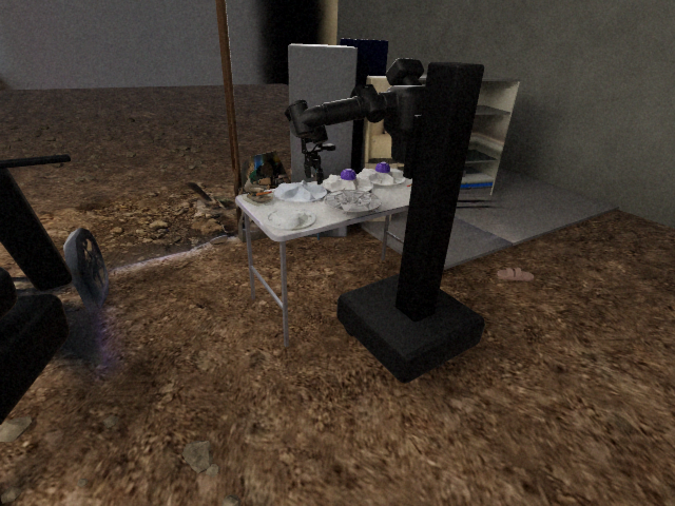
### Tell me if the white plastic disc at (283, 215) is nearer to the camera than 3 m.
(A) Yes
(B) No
(A)

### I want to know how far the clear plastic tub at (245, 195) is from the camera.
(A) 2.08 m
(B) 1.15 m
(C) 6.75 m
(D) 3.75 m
(A)

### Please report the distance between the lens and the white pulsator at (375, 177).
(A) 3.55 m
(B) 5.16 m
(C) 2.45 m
(C)

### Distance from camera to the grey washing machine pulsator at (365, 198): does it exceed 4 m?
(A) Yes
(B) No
(B)

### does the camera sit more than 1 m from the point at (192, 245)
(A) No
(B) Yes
(B)

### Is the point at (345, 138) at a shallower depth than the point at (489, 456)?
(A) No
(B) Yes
(A)

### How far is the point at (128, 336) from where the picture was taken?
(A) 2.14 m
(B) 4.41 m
(A)

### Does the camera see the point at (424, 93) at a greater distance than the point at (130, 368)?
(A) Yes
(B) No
(B)

